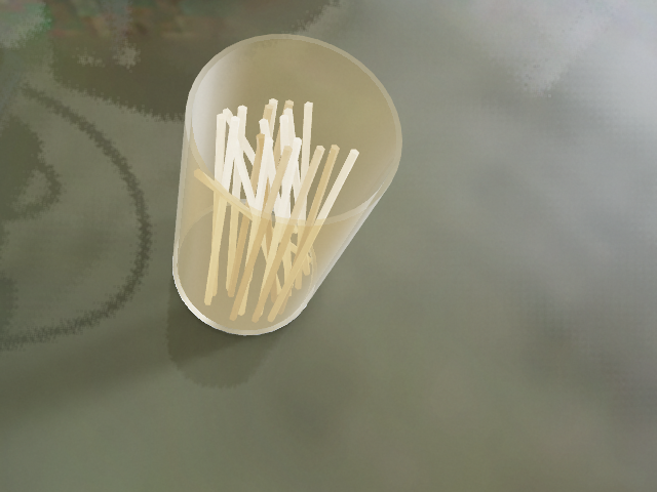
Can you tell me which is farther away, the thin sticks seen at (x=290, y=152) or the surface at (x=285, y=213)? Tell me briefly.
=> That would be the surface at (x=285, y=213).
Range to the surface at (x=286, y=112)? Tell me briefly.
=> It's roughly 15.7 centimetres from the lens.
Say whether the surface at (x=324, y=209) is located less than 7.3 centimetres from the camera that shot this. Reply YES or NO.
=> NO
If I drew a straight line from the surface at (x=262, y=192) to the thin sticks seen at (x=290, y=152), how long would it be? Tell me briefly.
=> They're about 1.5 centimetres apart.
